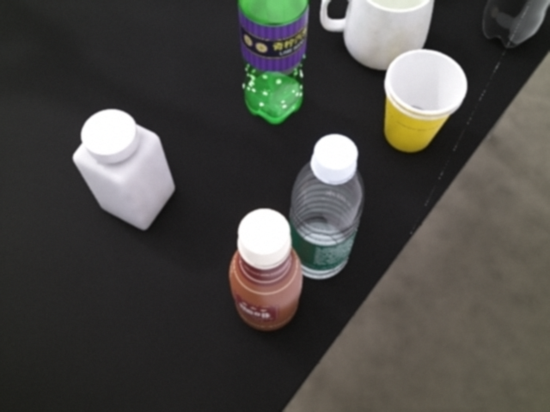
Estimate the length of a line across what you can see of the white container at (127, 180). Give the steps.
True span: about 7.5 cm
Edge pixels: (93, 193), (168, 167)
Span in pixels = sqrt((168 - 93)^2 + (193 - 167)^2) = 79 px
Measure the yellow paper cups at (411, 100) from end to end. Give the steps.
True span: about 9.8 cm
Edge pixels: (385, 133), (448, 57)
Span in pixels = sqrt((448 - 385)^2 + (133 - 57)^2) = 99 px
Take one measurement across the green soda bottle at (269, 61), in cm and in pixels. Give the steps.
True span: about 5.7 cm
Edge pixels: (244, 61), (303, 61)
Span in pixels = 303 - 244 = 59 px
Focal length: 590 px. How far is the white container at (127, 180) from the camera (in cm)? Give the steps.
Distance from the camera = focal length * true span / span in pixels = 590 * 7.5 / 79 = 56.0 cm
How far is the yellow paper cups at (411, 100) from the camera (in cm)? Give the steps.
Distance from the camera = focal length * true span / span in pixels = 590 * 9.8 / 99 = 58.4 cm
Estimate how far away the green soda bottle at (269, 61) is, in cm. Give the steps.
Distance from the camera = focal length * true span / span in pixels = 590 * 5.7 / 59 = 57.0 cm
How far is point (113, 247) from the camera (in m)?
0.579
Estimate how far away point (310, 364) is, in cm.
52.9
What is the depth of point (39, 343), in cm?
53.7
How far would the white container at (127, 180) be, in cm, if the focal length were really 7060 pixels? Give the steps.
Distance from the camera = focal length * true span / span in pixels = 7060 * 7.5 / 79 = 670.3 cm
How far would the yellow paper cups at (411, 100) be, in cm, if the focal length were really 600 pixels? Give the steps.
Distance from the camera = focal length * true span / span in pixels = 600 * 9.8 / 99 = 59.4 cm
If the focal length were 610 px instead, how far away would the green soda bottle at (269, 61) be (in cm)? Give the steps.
Distance from the camera = focal length * true span / span in pixels = 610 * 5.7 / 59 = 58.9 cm
